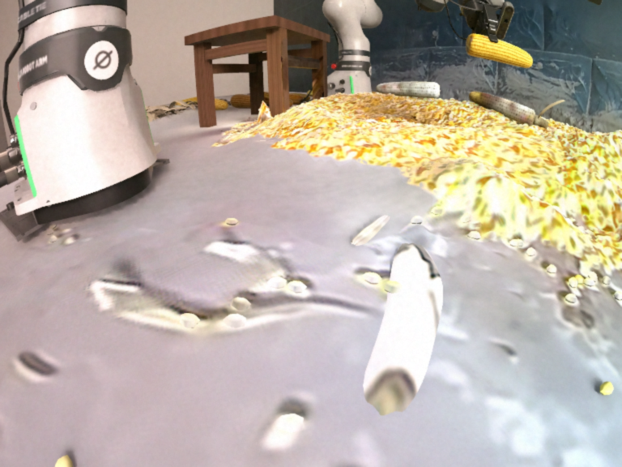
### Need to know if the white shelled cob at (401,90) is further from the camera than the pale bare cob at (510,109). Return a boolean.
True

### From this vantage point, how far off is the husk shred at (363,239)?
About 0.176 m.

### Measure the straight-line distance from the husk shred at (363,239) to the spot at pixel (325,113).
About 0.316 m.

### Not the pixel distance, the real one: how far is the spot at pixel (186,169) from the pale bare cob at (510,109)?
About 0.510 m.

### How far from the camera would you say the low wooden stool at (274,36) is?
About 0.488 m.

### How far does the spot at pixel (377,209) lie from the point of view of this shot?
About 0.218 m.

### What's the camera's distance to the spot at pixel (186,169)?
About 0.339 m.

